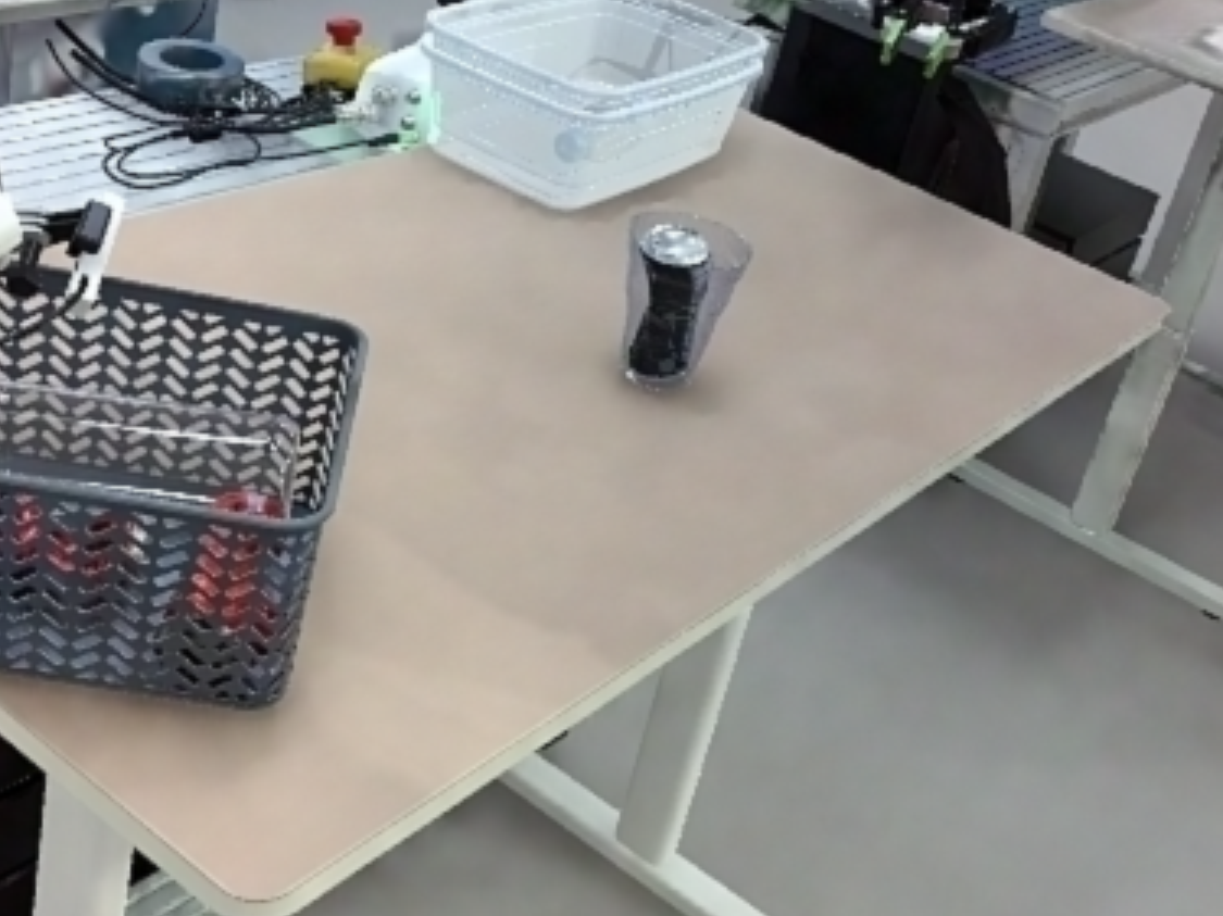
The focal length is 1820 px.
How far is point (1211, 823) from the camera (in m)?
2.48
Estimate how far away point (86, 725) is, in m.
0.92
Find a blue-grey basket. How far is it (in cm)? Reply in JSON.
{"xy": [37, 614], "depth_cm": 91.6}
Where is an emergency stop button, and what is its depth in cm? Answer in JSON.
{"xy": [334, 66], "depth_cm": 204.0}
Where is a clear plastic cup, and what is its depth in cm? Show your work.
Location: (683, 295)
Opposite edges: (625, 374), (700, 218)
Apparent span = sqrt((700 - 625)^2 + (374 - 218)^2) = 173 px
True span ≈ 13.3 cm
Depth = focal length * true span / apparent span = 1820 * 13.3 / 173 = 139.9 cm
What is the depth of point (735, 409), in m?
1.37
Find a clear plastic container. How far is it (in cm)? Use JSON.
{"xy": [494, 135], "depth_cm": 161.9}
